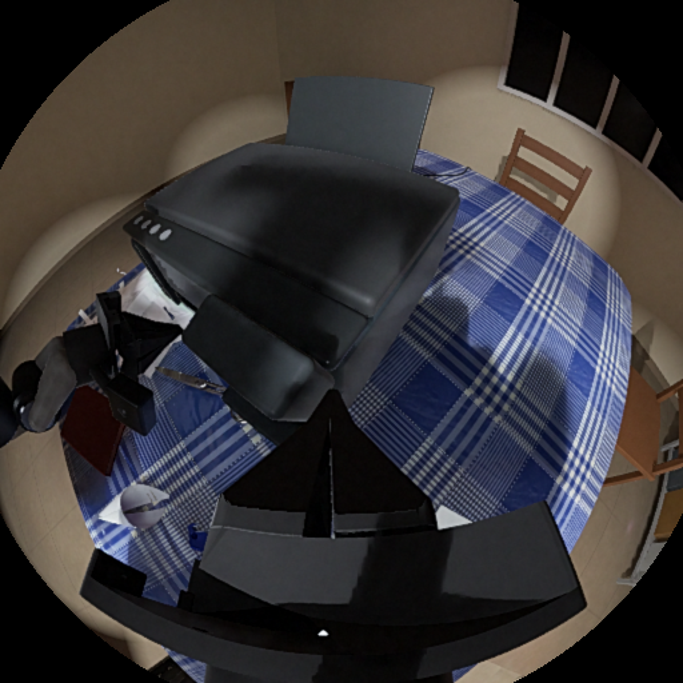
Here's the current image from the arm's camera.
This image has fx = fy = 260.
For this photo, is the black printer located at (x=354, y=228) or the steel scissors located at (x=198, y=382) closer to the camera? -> The black printer.
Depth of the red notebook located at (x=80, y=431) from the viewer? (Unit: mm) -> 243mm.
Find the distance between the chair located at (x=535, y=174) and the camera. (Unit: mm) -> 784mm.
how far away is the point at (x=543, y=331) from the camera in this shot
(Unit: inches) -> 13.6in.
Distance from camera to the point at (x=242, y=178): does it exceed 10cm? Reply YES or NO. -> YES.
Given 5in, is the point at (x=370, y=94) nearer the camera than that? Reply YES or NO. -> NO.
